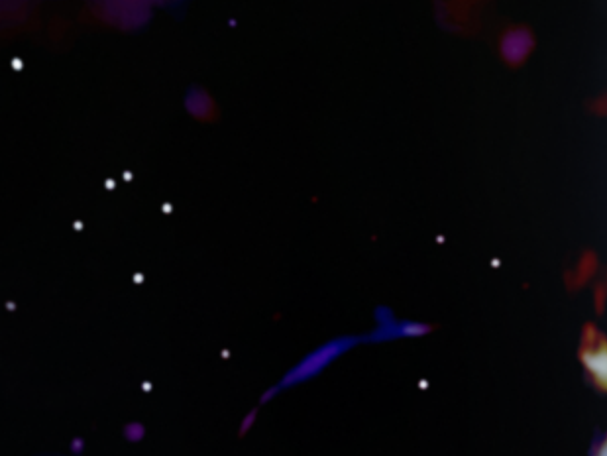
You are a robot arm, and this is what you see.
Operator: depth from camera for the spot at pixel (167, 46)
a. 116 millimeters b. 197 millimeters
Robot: b. 197 millimeters
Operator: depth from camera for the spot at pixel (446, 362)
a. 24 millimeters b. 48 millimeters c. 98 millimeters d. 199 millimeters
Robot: d. 199 millimeters
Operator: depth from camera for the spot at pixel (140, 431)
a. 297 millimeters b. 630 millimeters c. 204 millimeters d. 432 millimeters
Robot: c. 204 millimeters
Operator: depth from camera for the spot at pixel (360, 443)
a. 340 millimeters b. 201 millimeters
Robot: b. 201 millimeters
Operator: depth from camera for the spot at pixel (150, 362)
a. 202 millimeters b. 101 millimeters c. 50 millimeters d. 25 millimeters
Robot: a. 202 millimeters
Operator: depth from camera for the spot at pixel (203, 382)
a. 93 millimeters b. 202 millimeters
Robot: b. 202 millimeters
